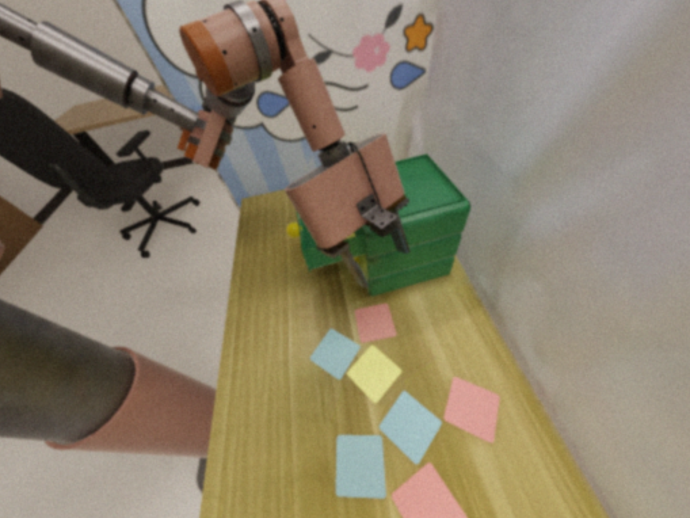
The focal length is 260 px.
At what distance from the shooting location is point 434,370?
1.626 feet

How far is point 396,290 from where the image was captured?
611mm

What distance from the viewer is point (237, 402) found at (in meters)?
0.508

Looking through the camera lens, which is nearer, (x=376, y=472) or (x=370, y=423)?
(x=376, y=472)

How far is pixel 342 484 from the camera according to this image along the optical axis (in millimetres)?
411

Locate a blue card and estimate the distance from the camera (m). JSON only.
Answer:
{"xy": [422, 425], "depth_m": 0.445}

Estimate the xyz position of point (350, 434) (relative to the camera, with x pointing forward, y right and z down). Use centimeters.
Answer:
(45.2, 0.8, 30.1)

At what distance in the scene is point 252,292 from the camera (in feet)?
2.187

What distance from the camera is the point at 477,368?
1.604 feet

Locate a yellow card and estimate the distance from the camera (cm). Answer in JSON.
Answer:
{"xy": [377, 377], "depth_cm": 50.0}

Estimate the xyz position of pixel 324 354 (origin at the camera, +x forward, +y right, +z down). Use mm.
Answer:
(541, -43, 197)

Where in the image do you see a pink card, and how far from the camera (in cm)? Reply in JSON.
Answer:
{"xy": [431, 494], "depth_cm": 39.2}

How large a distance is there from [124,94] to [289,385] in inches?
23.54

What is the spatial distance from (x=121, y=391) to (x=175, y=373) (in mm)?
156

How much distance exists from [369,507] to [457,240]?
0.462 meters

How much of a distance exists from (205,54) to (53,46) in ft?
1.259

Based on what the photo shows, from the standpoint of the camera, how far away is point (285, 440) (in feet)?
1.507

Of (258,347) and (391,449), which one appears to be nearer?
(391,449)

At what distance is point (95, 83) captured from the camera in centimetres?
40.9

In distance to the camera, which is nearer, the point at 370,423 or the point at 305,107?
the point at 305,107
